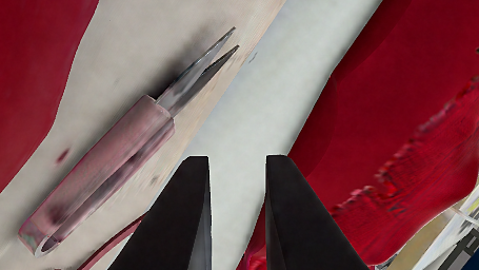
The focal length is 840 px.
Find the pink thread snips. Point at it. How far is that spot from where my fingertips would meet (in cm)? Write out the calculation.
Where the fingertips would meet: at (237, 190), depth: about 11.5 cm
Pink thread snips: at (135, 134), depth: about 29.1 cm
Ahead = object depth - fingertip depth = 29.1 - 11.5 = 17.6 cm
Right of the fingertips: about -3.0 cm
Down from the fingertips: about 1.0 cm
Total distance = sqrt(ahead^2 + right^2 + down^2) = sqrt(17.6^2 + (-3.0)^2 + 1.0^2) = 17.9 cm
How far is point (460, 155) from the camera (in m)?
0.463
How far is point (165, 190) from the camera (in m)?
0.098
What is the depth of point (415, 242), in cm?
148.4
